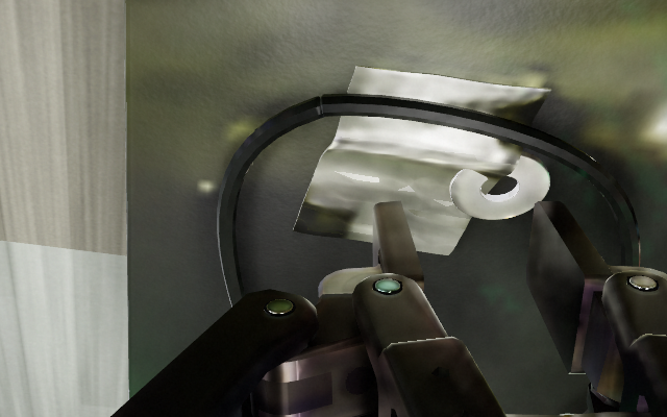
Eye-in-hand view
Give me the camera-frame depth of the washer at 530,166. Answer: About 16.2 centimetres
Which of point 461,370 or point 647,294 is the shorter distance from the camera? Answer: Point 461,370
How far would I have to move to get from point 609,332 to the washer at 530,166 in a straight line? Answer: About 4.6 centimetres
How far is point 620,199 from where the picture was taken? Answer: About 16.3 centimetres
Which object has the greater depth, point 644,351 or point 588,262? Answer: Point 588,262
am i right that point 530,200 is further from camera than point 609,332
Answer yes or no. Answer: Yes
